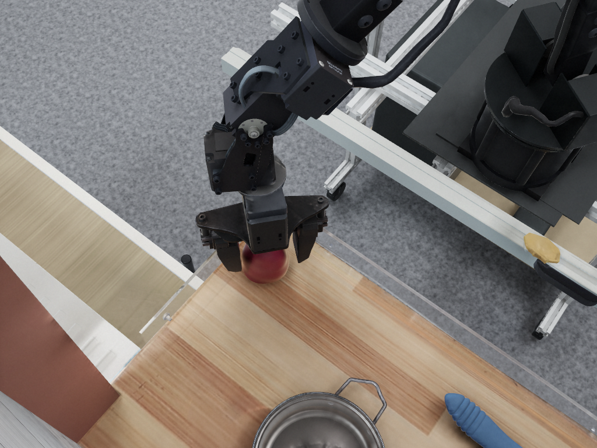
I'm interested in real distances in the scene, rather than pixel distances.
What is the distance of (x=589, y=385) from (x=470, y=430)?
2.439 feet

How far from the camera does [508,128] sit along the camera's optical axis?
0.549m

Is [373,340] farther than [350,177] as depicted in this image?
No

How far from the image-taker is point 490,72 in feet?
1.882

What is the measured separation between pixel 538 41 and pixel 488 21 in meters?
0.569

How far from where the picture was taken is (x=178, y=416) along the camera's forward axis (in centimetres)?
53.1

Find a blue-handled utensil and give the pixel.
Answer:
(469,423)

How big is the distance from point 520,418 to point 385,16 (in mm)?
332

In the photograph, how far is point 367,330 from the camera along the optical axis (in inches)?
22.28

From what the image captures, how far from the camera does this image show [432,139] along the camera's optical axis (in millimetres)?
649

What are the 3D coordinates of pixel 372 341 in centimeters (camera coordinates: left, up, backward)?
(-6.0, -9.6, -56.2)

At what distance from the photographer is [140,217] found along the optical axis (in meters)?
1.288

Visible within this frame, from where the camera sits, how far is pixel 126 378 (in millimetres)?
543

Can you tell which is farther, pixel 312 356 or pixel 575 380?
pixel 575 380

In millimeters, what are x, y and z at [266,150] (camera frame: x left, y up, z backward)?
(20, 47, -438)

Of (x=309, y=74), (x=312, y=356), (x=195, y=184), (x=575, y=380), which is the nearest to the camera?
(x=309, y=74)

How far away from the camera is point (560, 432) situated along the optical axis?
0.531 meters

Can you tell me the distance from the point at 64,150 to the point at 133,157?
138 mm
